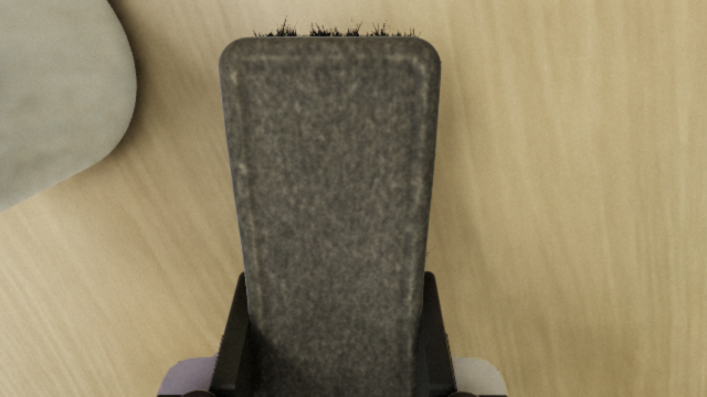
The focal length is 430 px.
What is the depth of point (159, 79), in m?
0.174
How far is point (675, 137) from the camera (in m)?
0.181
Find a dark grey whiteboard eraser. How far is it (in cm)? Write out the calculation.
Location: (314, 253)
Edges: (235, 207), (430, 207)
Size in pixels = 430 - 235 = 195 px
Real size: about 4.7 cm
Distance = focal length * real size / size in pixels = 430 * 4.7 / 195 = 10.4 cm
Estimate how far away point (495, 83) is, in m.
0.173
